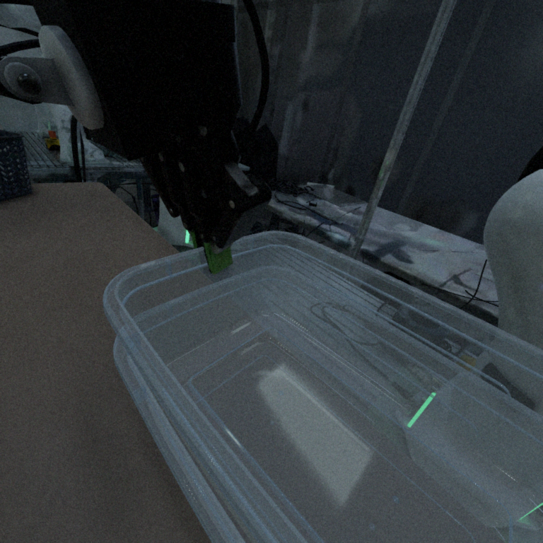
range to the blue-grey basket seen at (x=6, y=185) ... 65 cm
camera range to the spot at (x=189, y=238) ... 78 cm
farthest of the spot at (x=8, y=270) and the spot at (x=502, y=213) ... the spot at (x=8, y=270)
